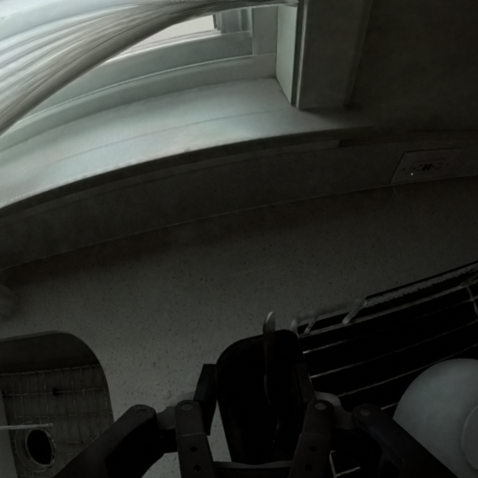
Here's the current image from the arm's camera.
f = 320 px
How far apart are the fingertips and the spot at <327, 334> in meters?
0.188 m from the fingertips.
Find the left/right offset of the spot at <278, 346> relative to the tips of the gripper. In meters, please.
Approximately 0.019 m to the right.
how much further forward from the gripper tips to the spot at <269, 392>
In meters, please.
About 0.045 m, forward only.
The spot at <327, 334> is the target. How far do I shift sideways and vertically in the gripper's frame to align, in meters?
You'd move 0.079 m to the right and 0.053 m down.
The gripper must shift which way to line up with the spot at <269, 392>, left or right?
The spot at <269, 392>? right.
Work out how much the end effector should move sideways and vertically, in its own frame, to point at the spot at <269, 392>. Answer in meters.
Aligning the claw with the spot at <269, 392> in the tool frame takes 0.011 m to the right and 0.044 m down.
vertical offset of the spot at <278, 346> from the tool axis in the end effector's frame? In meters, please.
For the arm to point straight at the spot at <278, 346>, its up/down shift in the gripper frame is 0.025 m down.
